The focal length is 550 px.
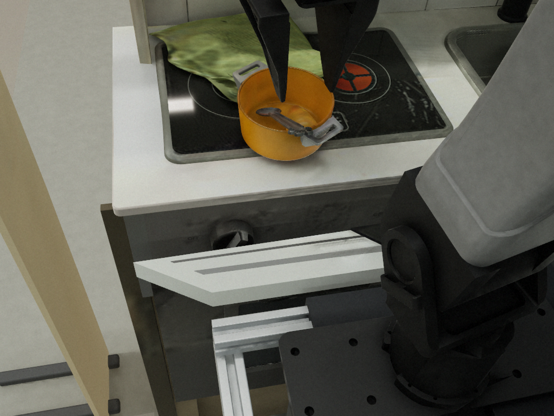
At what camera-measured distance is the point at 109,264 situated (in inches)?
48.77

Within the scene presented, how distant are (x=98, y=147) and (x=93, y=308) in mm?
501

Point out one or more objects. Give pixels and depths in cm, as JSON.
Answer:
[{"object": "grey utensil", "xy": [288, 124], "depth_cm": 47.2}]

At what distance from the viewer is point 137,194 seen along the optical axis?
1.539ft

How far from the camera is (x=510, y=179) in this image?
0.220 metres

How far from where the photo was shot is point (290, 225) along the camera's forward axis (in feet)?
1.753

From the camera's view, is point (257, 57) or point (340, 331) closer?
point (340, 331)

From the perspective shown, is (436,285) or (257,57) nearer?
(436,285)

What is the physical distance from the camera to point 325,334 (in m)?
0.373

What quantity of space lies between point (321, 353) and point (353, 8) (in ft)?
0.763

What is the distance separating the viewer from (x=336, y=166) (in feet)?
1.653

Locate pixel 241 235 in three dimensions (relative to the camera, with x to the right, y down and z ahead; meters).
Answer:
(-0.032, 0.025, 0.500)

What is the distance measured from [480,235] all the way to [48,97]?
160.4cm

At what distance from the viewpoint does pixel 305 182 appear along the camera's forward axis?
489 millimetres

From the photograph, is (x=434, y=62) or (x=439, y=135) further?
(x=434, y=62)

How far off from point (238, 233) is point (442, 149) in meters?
0.277

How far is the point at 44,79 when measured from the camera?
166.7cm

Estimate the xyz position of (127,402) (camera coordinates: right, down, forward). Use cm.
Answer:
(-28.0, 36.3, 103.6)
